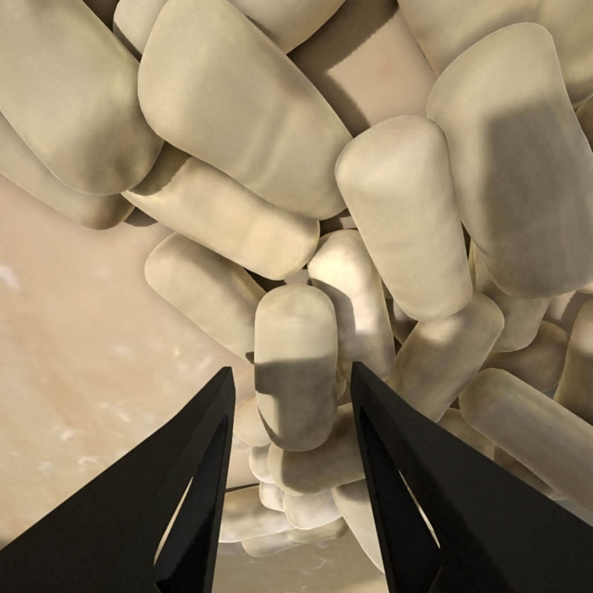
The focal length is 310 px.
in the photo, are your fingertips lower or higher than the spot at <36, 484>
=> higher
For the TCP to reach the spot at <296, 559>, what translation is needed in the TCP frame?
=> 0.2 cm to the right, 24.5 cm down and 3.3 cm forward
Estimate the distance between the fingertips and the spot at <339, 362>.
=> about 2.3 cm
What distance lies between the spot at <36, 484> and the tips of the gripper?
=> about 20.5 cm
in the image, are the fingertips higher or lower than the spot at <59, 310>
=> lower
